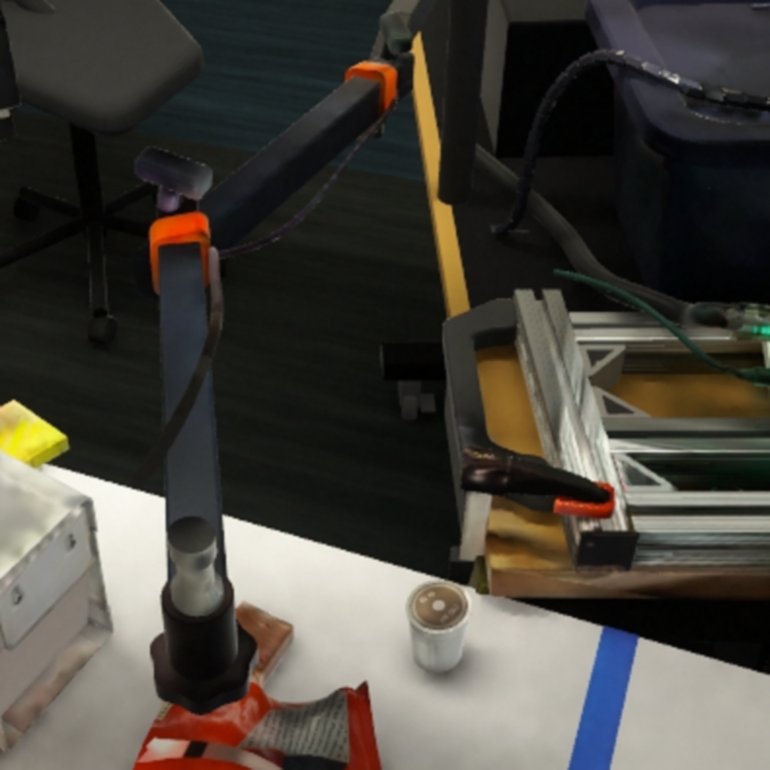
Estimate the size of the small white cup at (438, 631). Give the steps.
Actual span ~ 6.2 cm
Opposite edges: (438, 579), (438, 672)
Apparent span = 672 - 579 = 93 px
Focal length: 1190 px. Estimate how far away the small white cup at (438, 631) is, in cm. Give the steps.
Distance from the camera = focal length * actual span / apparent span = 1190 * 6.2 / 93 = 79.3 cm
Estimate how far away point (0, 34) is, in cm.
65.8
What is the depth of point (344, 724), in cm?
70.3
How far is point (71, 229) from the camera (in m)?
2.473
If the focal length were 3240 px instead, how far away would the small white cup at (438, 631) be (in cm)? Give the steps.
Distance from the camera = focal length * actual span / apparent span = 3240 * 6.2 / 93 = 216.0 cm
